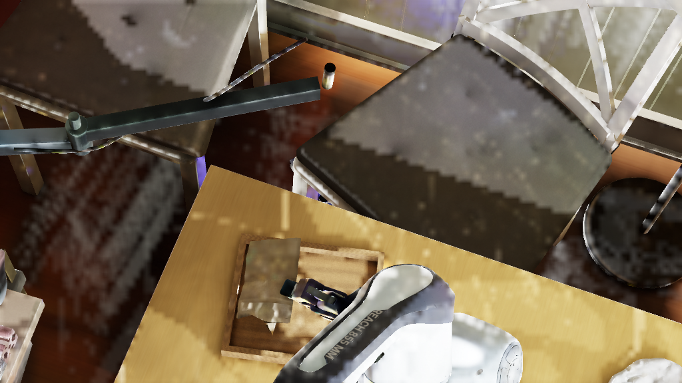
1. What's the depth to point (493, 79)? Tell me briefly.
7 feet or so.
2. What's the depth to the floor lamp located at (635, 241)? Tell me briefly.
8 feet or so.
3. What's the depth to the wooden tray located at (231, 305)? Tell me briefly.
5 feet or so.
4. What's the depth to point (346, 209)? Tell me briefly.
7 feet or so.
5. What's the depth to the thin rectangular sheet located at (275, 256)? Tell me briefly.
5 feet or so.
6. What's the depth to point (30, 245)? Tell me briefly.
8 feet or so.
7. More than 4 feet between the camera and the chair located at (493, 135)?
Yes
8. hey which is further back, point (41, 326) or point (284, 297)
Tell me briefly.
Point (41, 326), by depth.
